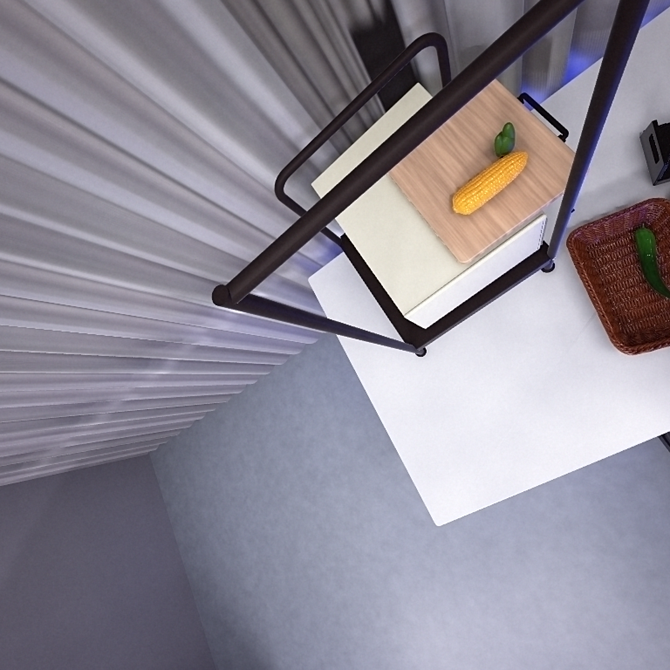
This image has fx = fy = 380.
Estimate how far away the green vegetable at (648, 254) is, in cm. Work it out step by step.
Actual span ≈ 15.5 cm
Edge pixels: (638, 228), (666, 297)
Span in the image = √((666 − 638)² + (297 − 228)²) = 74 px
Depth = focal length × actual span ÷ span in the image = 380 × 15.5 ÷ 74 = 79.6 cm
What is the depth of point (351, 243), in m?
1.006
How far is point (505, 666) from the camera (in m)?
1.499
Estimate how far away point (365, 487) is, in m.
1.817
